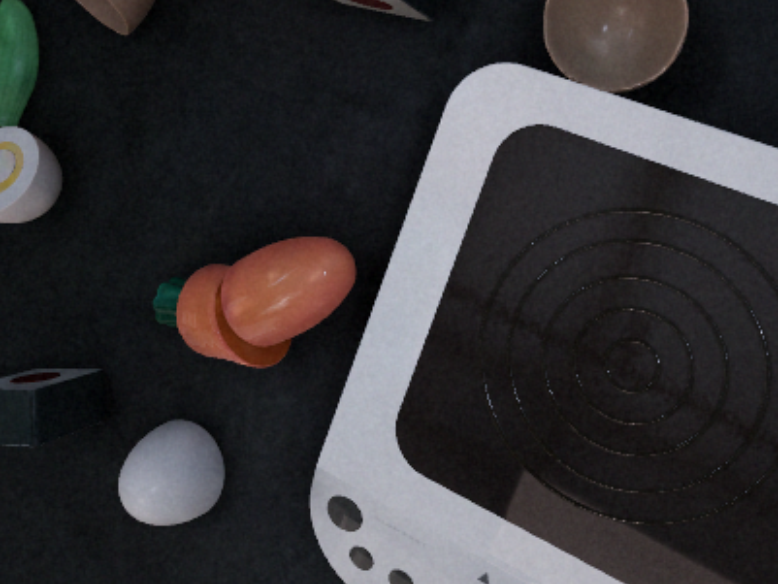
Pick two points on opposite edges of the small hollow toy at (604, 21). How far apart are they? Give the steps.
Physical size ≈ 4.2 cm
Edge pixels: (543, 21), (688, 21)
Size in the image = 688 − 543 = 145 px
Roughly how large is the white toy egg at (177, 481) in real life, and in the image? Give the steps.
Physical size ≈ 3.7 cm
Edge pixels: (138, 442), (207, 511)
Size in the image = √((207 − 138)² + (511 − 442)²) = 98 px
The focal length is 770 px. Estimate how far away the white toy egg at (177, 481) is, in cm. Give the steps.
Distance from the camera = focal length × physical size ÷ size in the image = 770 × 3.7 ÷ 98 = 29.1 cm
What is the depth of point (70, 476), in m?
0.324
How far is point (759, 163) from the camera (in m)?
0.204
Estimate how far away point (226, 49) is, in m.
0.299
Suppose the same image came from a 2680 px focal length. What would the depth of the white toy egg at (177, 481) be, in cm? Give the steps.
Distance from the camera = focal length × physical size ÷ size in the image = 2680 × 3.7 ÷ 98 = 101.2 cm
